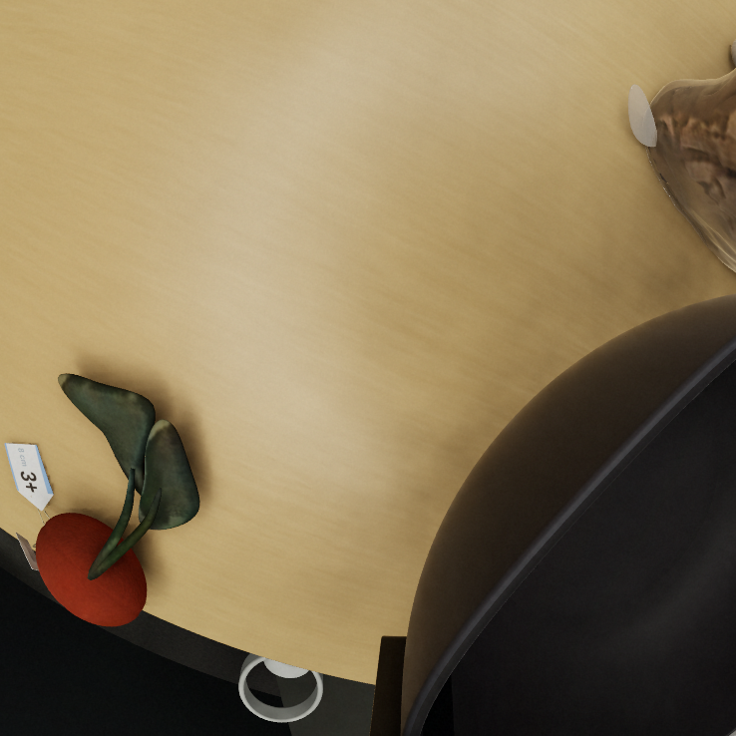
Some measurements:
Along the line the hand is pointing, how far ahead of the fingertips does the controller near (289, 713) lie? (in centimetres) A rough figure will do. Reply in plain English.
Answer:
The approach-axis offset between the TCP and the controller near (289, 713) is 19cm.
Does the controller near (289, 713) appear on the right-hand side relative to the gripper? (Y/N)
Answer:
N
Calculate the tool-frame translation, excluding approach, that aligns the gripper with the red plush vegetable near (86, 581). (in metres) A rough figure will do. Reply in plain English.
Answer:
The sideways and vertical offset from the gripper's axis to the red plush vegetable near (86, 581) is 0.20m to the left and 0.09m down.
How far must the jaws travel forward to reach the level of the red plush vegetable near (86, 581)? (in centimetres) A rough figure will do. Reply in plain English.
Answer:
Projected onto the approach axis, the distance from the fingertips to the red plush vegetable near (86, 581) comes to 8cm.
